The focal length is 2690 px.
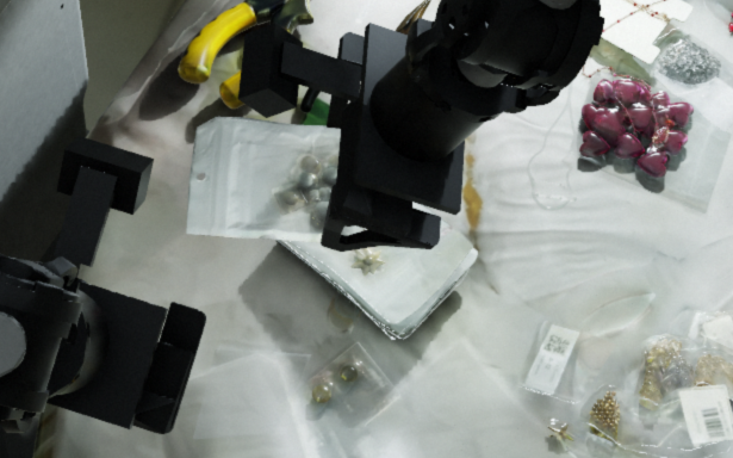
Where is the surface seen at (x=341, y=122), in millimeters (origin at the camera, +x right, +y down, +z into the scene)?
(-15, -63, 1602)

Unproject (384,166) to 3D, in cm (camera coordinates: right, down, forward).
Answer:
(1.0, -3.5, 149.2)

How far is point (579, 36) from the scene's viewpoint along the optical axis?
139.8cm

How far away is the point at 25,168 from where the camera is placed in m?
1.757

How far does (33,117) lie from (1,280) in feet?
1.622

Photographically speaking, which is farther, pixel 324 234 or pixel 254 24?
pixel 254 24

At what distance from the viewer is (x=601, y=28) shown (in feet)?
4.600

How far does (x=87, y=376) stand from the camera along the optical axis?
1369mm

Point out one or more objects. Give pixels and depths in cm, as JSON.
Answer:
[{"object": "empty zip bag", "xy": [230, 385], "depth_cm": 160.7}]

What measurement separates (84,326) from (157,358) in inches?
3.58

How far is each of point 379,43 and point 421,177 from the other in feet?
0.273

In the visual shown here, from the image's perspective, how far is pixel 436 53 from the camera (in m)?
1.456

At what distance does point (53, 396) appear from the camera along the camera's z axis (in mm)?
1391

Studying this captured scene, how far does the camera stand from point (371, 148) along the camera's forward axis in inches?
58.78

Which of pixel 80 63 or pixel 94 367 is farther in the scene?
pixel 80 63

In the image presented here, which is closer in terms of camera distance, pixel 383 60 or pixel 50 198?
pixel 383 60

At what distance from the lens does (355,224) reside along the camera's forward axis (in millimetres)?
1507
